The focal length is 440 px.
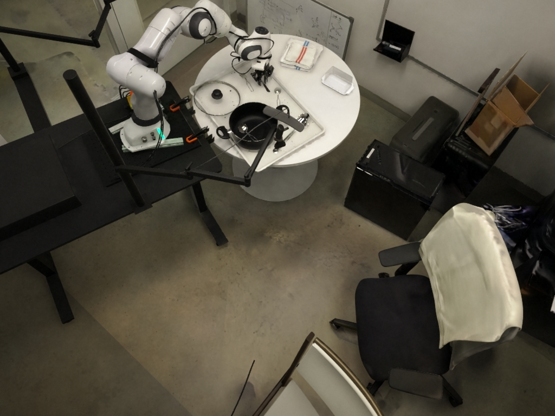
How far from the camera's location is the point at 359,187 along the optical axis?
8.613 feet

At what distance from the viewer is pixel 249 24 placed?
350.6 centimetres

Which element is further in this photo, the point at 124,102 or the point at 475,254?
the point at 124,102

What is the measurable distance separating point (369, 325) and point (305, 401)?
1.543 ft

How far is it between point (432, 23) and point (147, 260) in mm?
2165

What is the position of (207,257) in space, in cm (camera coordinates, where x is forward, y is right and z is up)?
(272.7, -43.1, -30.1)

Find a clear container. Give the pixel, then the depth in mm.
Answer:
(338, 80), 2354 mm

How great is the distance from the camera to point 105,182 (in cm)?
194.3

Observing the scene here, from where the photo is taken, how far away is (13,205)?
179.8 cm

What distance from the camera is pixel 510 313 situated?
1.591 m

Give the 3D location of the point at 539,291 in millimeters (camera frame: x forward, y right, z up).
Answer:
(2136, 1259, -400)

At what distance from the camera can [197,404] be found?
2347 millimetres

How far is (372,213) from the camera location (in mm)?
2769

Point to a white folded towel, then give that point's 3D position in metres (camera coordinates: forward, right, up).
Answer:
(321, 47), at (2.538, 0.250, 0.916)

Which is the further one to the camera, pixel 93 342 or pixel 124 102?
pixel 93 342

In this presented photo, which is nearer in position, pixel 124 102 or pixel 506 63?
pixel 124 102

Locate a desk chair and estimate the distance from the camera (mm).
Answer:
(470, 242), 1782 mm

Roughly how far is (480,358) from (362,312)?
0.819 m

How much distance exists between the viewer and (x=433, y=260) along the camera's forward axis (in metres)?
1.992

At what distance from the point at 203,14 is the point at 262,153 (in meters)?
0.635
